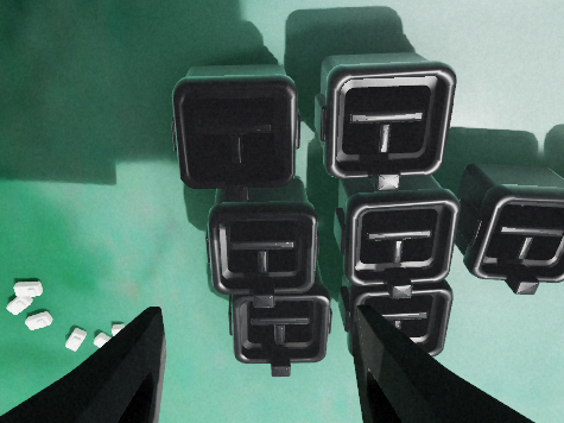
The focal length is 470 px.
Next: the point at (513,191) or the small white block at pixel (19,288), which is closer to the camera?
(A) the point at (513,191)
(B) the small white block at pixel (19,288)
Answer: A
the small black open box at pixel (252,149) vs the point at (125,420), which is further away
(A) the small black open box at pixel (252,149)
(B) the point at (125,420)
Answer: A
What's the spatial distance between the small black open box at pixel (252,149) and the small white block at pixel (19,288)?
(A) 9.7 centimetres
(B) 20.2 centimetres
Answer: A
How far from the camera would you say the point at (443,252) is?
(A) 13.9 centimetres
(B) 21.8 centimetres
Answer: A
If I drew a straight line from the point at (490,176) to the point at (443,252), how long would it be?
(A) 1.3 centimetres
(B) 2.6 centimetres
(C) 0.6 centimetres
Answer: B
Tell me the distance from the viewpoint to the point at (542,180).
(A) 26.9 centimetres
(B) 95.4 centimetres
(C) 50.7 centimetres
(D) 14.3 centimetres
Answer: D
Check: the point at (80,411) nearer than 10 centimetres to camera?
(A) Yes
(B) No
Answer: A
For my depth test, please say which of the point at (490,176) and the point at (251,128) is the farther object.
(A) the point at (251,128)
(B) the point at (490,176)
Answer: B
